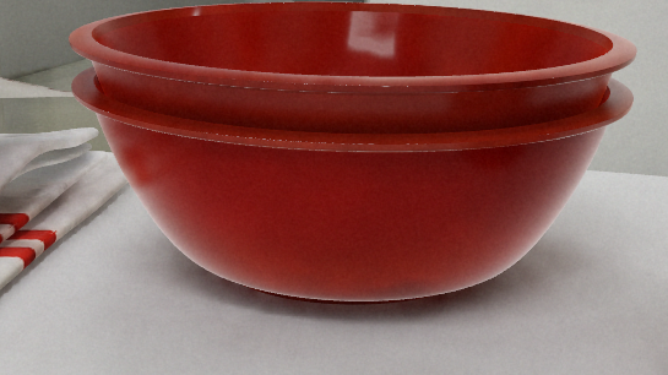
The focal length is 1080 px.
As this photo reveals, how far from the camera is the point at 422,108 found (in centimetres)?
24.9

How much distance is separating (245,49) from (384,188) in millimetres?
141

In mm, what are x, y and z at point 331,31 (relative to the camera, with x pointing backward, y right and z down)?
(-390, -1, -57)

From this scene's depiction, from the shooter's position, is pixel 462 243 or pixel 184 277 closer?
pixel 462 243

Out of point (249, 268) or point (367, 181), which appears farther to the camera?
point (249, 268)

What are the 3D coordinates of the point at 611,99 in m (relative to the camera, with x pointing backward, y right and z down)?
(-0.294, 0.075, -0.024)

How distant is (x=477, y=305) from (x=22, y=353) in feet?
0.40

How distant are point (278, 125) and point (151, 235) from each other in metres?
0.12

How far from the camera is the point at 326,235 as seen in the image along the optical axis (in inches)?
10.41

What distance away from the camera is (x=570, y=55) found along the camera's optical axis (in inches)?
13.33

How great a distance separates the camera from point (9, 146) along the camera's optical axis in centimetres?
35.3

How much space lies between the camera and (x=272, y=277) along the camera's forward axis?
0.923 ft

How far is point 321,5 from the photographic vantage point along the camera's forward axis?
1.281 feet

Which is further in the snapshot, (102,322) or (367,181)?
(102,322)

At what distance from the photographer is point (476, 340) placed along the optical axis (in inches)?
10.90

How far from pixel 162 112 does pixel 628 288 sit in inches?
5.63

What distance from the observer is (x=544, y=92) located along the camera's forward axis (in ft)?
0.86
